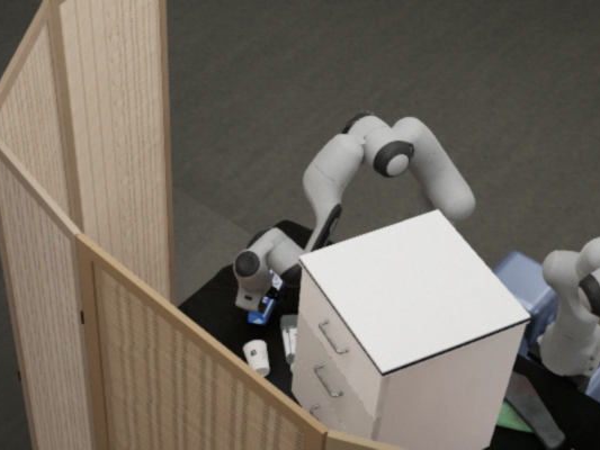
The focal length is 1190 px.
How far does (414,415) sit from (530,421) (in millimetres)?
538

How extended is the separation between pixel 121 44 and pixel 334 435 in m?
1.61

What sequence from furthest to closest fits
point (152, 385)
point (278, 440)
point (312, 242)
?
point (312, 242) > point (152, 385) > point (278, 440)

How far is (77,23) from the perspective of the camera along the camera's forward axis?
3.01 m

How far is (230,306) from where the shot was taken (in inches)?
137.04

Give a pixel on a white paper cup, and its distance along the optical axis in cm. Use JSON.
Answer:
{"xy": [256, 352], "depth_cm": 328.8}

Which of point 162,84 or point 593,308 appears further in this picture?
point 162,84

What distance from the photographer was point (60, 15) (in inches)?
114.96

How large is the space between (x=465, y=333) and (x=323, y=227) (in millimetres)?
566

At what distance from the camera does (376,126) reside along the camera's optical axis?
10.265 feet

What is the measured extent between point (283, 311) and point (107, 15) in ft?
3.24

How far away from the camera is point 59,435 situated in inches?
120.26

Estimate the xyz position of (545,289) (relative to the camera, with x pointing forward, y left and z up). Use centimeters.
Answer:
(356.5, -73.3, -19.3)

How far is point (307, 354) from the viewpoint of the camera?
3.02 metres

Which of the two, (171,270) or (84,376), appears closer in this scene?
(84,376)

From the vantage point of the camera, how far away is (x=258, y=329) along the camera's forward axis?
11.239 feet

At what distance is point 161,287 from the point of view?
4.17 meters

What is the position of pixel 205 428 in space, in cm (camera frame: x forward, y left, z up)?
(232.3, 18.4, -39.6)
